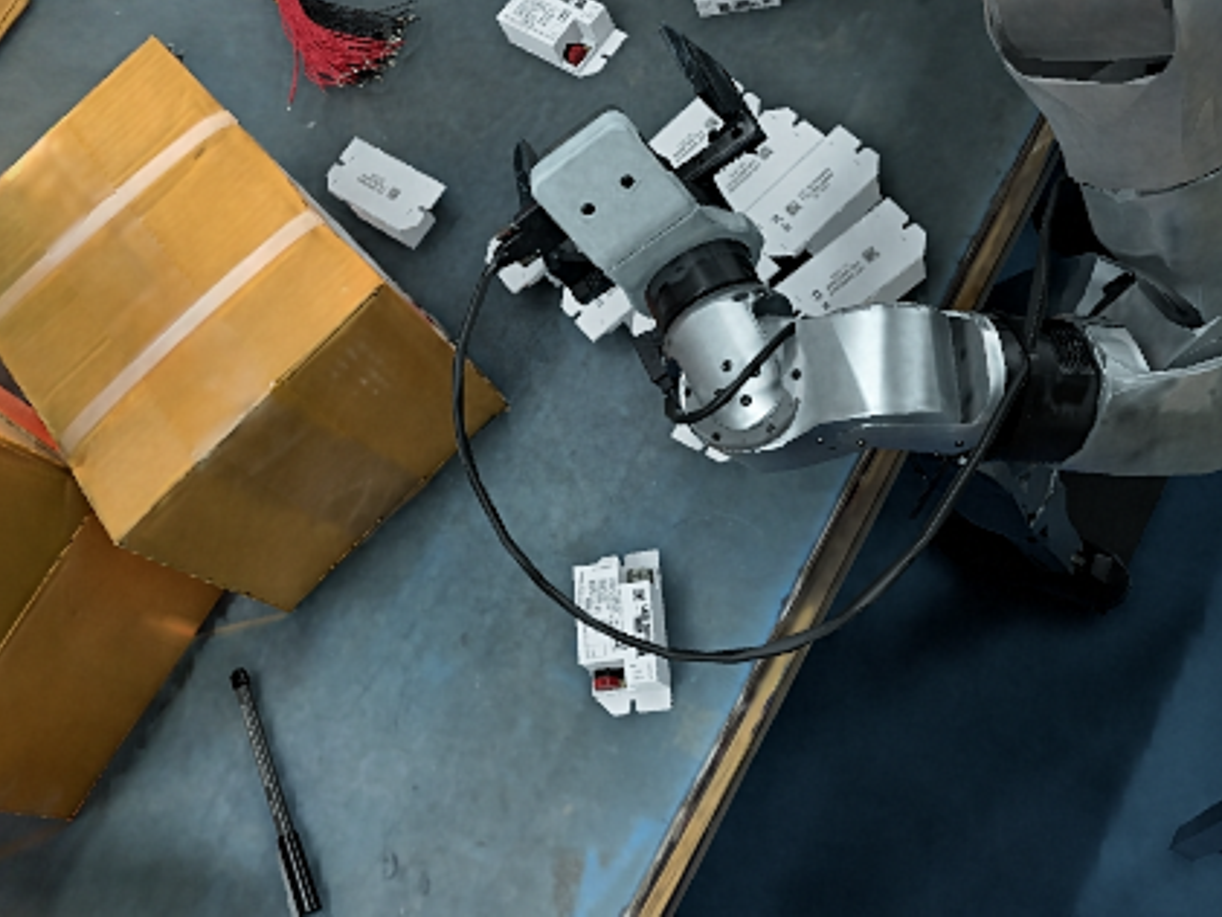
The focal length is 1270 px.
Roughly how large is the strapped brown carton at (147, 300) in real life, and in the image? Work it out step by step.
True size ≈ 28.3 cm
Edge pixels: (15, 163), (371, 531)
Apparent size = sqrt((371 - 15)^2 + (531 - 163)^2) = 512 px
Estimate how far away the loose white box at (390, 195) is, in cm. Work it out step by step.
True size ≈ 7.4 cm
Edge pixels: (338, 165), (434, 220)
Apparent size = sqrt((434 - 338)^2 + (220 - 165)^2) = 111 px
Distance = focal length * true size / apparent size = 1270 * 7.4 / 111 = 84.7 cm
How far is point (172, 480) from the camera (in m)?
0.59
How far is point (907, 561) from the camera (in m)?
0.48
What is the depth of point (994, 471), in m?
1.04
